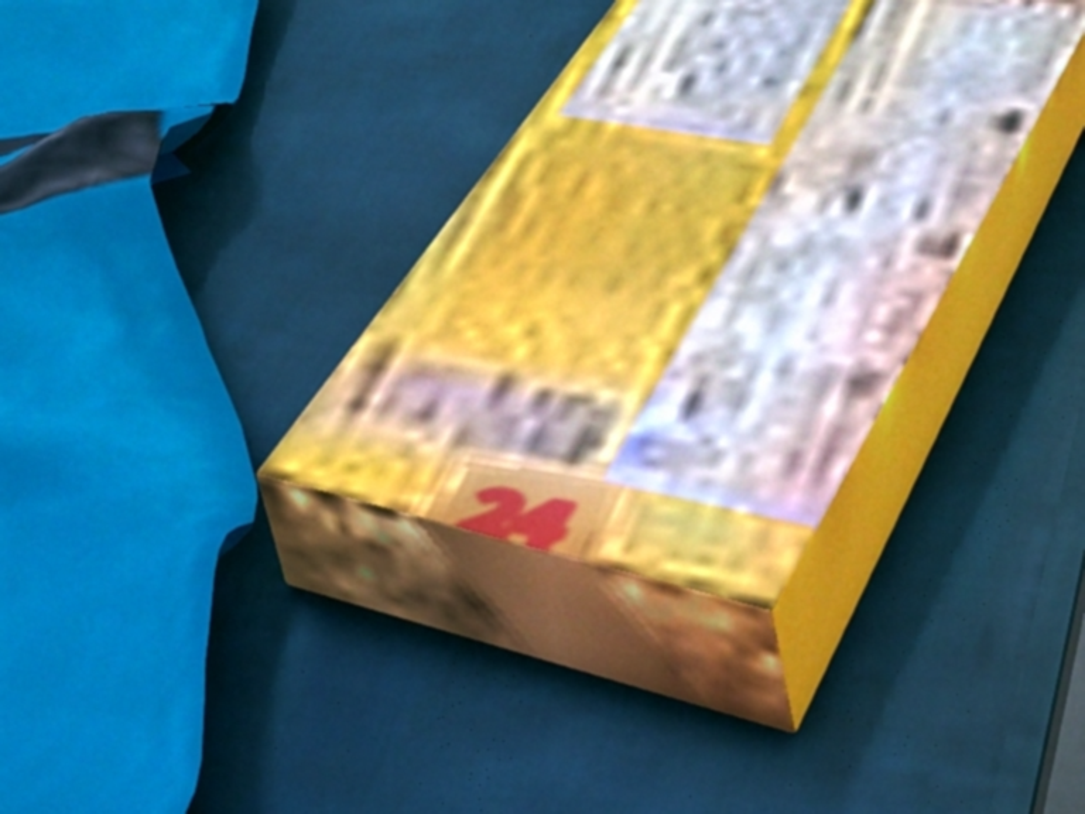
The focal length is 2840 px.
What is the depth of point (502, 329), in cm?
39.3
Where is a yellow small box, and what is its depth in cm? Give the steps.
Position in the image: (716, 370)
Opposite edges: (472, 190), (946, 416)
Apparent size = √((946 − 472)² + (416 − 190)²) = 525 px
True size ≈ 7.7 cm
Distance from the camera = focal length × true size / apparent size = 2840 × 7.7 / 525 = 41.7 cm
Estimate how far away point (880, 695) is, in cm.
36.7
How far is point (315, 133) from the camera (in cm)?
47.0
